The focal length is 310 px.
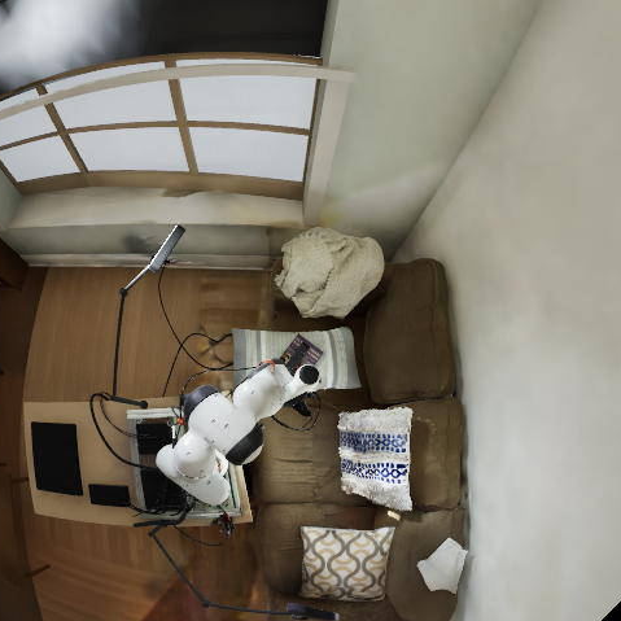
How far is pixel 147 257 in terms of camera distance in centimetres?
210.5

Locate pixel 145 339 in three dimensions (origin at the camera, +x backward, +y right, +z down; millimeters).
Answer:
(-2038, -1187, 221)

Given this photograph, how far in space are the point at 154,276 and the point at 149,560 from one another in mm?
2162

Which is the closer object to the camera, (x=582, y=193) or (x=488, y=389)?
(x=582, y=193)

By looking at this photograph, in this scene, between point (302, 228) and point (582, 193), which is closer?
point (582, 193)

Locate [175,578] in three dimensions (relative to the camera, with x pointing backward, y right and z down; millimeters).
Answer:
(-1459, -884, 1893)

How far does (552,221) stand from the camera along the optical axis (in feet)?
2.575

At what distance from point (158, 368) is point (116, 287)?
77.9 cm

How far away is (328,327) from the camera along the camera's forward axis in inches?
70.17

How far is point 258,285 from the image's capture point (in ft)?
7.517

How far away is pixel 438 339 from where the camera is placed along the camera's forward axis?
137.7cm

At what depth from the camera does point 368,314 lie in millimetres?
1751

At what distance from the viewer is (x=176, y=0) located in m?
0.741

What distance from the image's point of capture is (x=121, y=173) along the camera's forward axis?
1.659m

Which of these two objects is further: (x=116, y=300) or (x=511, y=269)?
(x=116, y=300)

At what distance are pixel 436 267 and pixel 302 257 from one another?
0.678 meters

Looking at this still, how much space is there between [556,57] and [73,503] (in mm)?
2657

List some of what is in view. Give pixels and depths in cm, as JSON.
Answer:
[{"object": "white cloth", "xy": [450, 560], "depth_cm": 98.4}, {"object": "beige blanket", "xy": [348, 275], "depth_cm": 152.4}, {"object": "seat cushion", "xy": [288, 537], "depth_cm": 130.6}]
